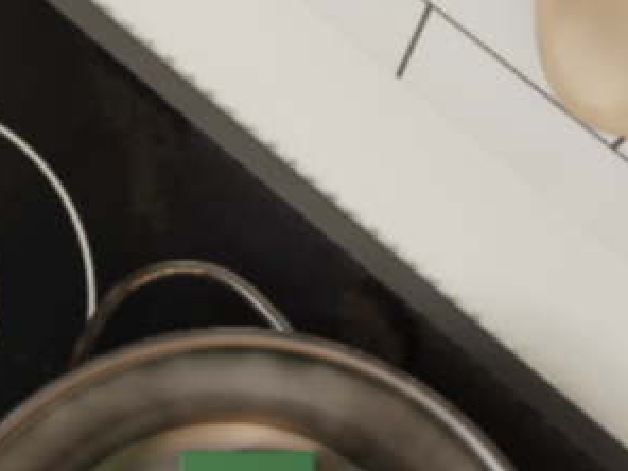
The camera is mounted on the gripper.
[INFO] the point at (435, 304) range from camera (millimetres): 258
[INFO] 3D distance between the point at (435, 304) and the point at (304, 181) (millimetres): 42
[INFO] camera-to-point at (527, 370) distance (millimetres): 256
